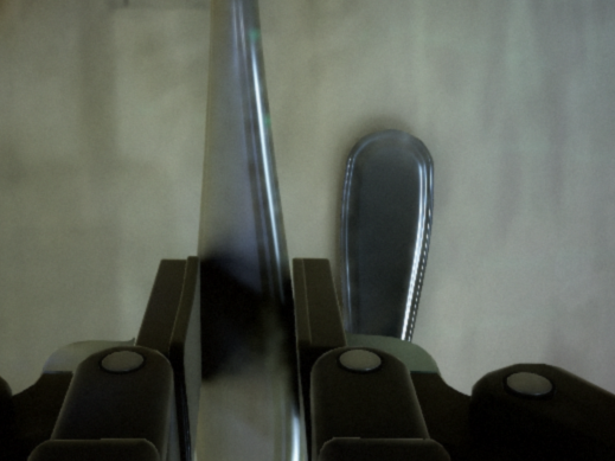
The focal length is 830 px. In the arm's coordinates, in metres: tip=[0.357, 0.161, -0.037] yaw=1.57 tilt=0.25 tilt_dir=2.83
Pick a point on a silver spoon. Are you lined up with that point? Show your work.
Silver spoon: at (372, 168)
Where the gripper would land: (232, 271)
Gap right in the image ≈ 0.033 m
Gap up in the image ≈ 0.025 m
Image right, in the arm's axes = (cos(yaw), sin(yaw)) = (cos(1.57), sin(1.57)) = (0.001, 1.000)
Image up, in the arm's axes = (-sin(yaw), cos(yaw)) = (-1.000, 0.001)
Move = gap right × image right + gap up × image up = 0.033 × (0.001, 1.000) + 0.025 × (-1.000, 0.001) = (-0.025, 0.033) m
New position = tip + move = (0.357, 0.161) + (-0.025, 0.033) = (0.332, 0.194) m
Length of the move = √((-0.025)² + 0.033²) = 0.041 m
Lined up (within 0.02 m)? 0.041 ≥ 0.02, so no
